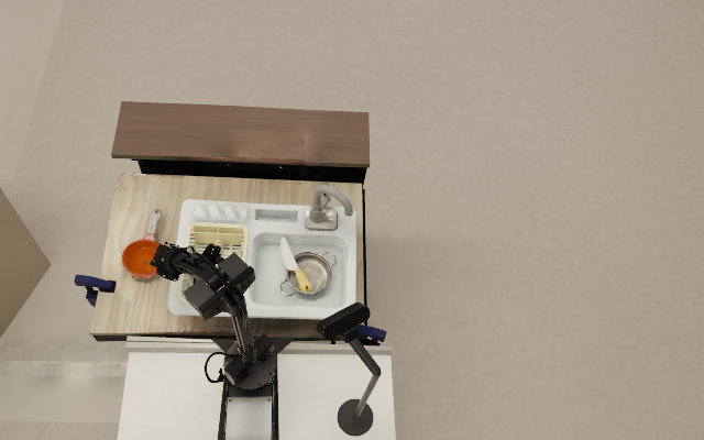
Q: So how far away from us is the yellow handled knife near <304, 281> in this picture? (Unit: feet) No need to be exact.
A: 5 ft.
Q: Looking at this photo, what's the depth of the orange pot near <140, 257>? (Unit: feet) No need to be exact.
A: 5 ft.
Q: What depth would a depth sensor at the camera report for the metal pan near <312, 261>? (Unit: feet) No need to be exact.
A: 5 ft.
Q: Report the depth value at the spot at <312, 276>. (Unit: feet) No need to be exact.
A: 5 ft.
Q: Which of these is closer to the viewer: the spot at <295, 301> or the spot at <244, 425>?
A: The spot at <244, 425>.
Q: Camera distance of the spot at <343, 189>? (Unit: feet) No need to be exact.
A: 5 ft.
